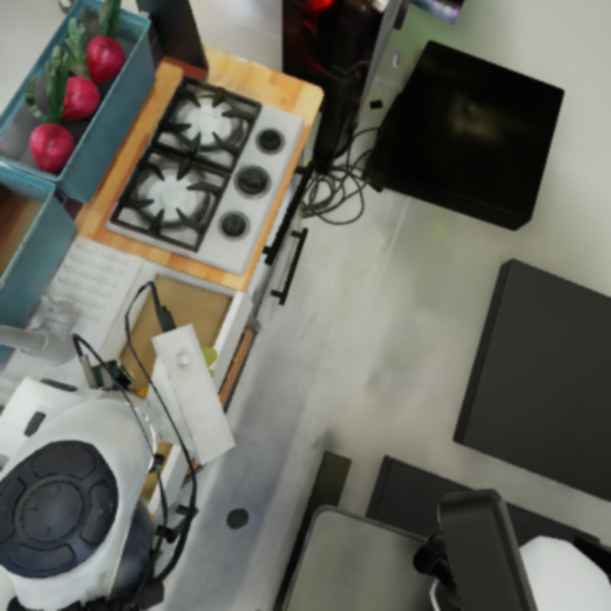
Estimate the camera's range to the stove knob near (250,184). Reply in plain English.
29.5 inches from the camera.
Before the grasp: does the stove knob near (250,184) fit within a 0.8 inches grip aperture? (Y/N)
N
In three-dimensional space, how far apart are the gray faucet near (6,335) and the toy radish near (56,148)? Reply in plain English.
Straight line: 9.2 inches.
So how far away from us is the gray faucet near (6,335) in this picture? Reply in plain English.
The gray faucet near (6,335) sits about 20.6 inches away.
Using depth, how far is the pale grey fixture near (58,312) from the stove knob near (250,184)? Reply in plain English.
Estimated: 12.6 inches.
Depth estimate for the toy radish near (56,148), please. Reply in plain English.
Maybe 23.3 inches.
